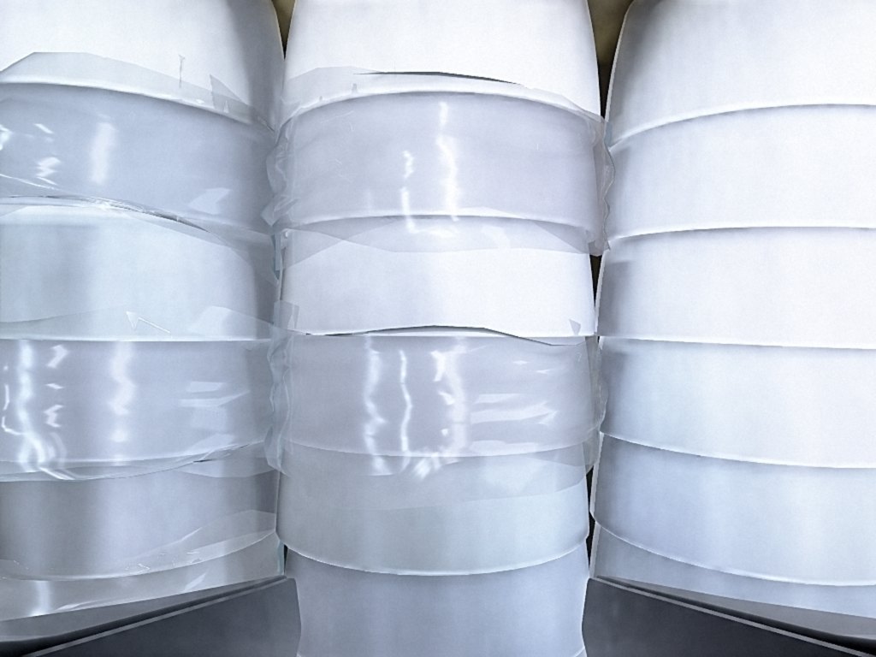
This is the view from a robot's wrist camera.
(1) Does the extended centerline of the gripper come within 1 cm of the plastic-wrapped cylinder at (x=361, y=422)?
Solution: No.
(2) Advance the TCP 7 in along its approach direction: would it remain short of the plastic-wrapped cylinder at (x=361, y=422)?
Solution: No.
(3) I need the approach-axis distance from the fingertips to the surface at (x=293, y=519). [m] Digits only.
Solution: 0.095
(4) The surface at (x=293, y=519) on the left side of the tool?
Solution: Yes.
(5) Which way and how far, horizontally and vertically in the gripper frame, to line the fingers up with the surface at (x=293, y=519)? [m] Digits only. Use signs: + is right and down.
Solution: [-0.048, 0.068]
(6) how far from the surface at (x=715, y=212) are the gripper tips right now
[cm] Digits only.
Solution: 15.3
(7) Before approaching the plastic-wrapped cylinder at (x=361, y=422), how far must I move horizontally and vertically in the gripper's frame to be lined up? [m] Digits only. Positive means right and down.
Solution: [-0.023, 0.025]
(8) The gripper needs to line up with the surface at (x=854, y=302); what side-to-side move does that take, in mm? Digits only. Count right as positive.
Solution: 121
